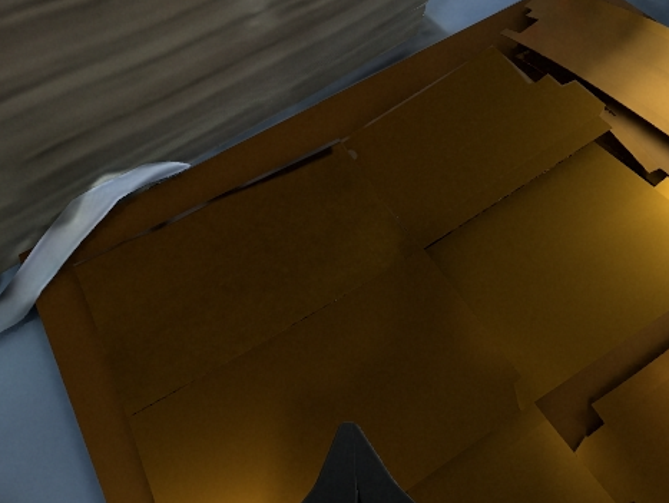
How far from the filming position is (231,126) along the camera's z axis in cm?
23.7

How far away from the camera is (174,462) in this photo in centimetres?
16.3

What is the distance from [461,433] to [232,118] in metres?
0.20

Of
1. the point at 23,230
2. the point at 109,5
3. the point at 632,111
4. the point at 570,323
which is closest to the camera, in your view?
the point at 109,5

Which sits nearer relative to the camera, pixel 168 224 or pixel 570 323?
pixel 570 323

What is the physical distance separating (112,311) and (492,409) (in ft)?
0.58

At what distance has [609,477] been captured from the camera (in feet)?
0.53

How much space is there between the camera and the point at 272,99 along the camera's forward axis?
0.789ft

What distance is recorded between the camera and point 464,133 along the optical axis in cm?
22.1

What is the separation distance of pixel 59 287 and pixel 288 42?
0.17m

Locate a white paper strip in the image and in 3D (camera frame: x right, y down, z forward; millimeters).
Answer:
[73, 214], at (-133, -19, 203)

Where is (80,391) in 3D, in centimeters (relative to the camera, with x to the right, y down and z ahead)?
(-11.3, 6.2, 17.7)

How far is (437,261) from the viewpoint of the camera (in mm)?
199

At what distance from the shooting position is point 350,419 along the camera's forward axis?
16.9 cm

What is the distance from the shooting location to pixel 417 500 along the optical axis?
15.7cm

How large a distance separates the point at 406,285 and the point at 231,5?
0.493 ft

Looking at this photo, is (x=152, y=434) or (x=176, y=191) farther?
(x=176, y=191)

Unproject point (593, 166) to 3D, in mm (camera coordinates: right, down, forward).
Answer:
(131, -43, 204)
